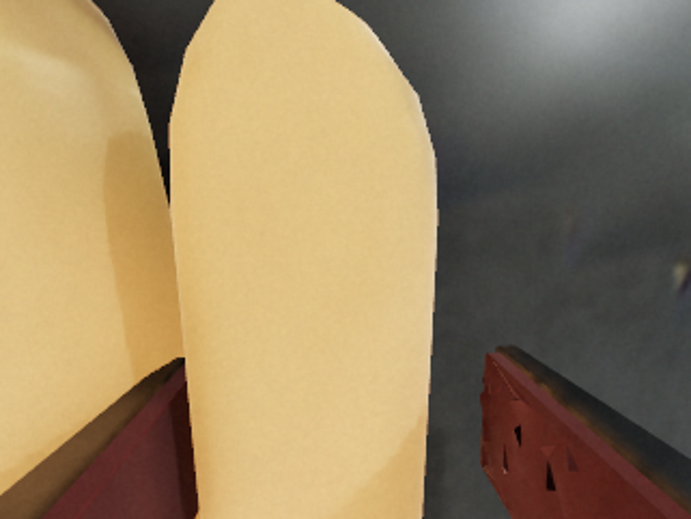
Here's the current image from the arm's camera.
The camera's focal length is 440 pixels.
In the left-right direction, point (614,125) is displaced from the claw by 2.4 inches to the right.
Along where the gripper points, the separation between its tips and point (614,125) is 1.4 inches.
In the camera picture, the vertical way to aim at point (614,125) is up.
